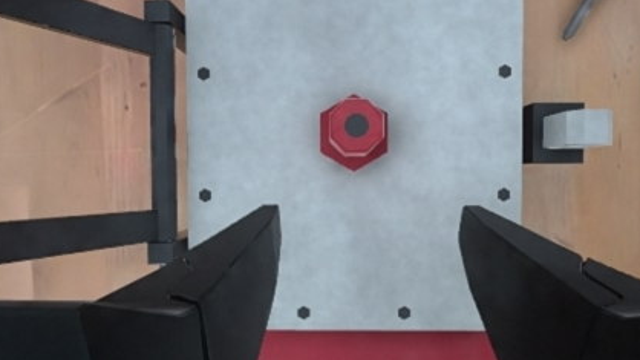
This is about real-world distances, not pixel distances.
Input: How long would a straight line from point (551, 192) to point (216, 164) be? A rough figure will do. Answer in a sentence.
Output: That's roughly 8 inches.
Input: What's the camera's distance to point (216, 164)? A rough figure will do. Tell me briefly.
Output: About 7 inches from the camera.
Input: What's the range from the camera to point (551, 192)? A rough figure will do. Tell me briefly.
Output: 10 inches, roughly.
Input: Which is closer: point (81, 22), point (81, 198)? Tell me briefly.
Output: point (81, 22)
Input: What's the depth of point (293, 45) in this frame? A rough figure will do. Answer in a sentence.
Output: It's about 7 inches away.
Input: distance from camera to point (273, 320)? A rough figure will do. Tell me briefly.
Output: Looks like 7 inches.
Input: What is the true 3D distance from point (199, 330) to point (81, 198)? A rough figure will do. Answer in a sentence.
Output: That's roughly 9 inches.
